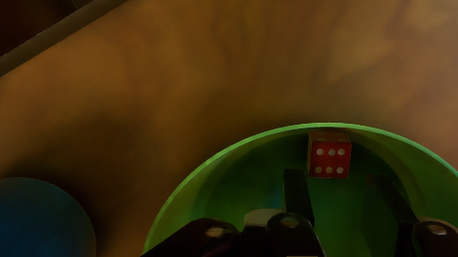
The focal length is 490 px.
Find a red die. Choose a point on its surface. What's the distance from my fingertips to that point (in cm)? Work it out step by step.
Where the fingertips would meet: at (331, 196), depth ≈ 17.1 cm
Red die: at (329, 148), depth ≈ 18.1 cm
Ahead = object depth - fingertip depth = 18.1 - 17.1 = 1.0 cm
Right of the fingertips ≈ 0.1 cm
Down from the fingertips ≈ -1.6 cm
Straight-line distance = √(ahead² + right² + down²) = √(1.0² + 0.1² + (-1.6)²) = 1.9 cm
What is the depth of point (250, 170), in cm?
19.9
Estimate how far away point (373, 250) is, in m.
0.155
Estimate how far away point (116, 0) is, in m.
0.226
